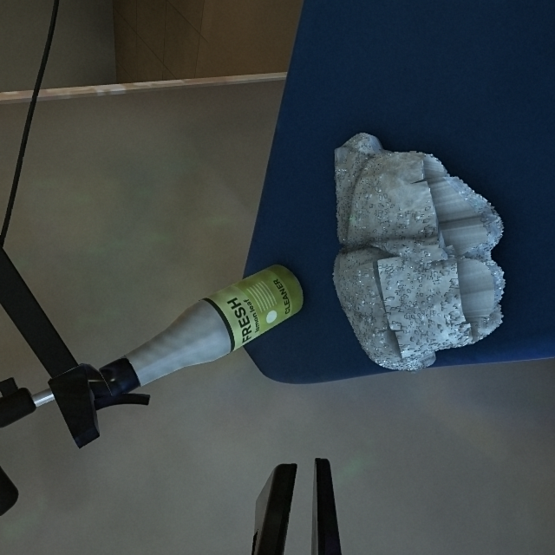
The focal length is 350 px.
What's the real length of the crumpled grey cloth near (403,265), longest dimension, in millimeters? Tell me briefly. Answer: 156 mm.
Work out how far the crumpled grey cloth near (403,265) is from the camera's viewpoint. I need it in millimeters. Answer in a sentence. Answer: It's roughly 214 mm from the lens.
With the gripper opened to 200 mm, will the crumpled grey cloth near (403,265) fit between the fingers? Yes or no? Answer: yes
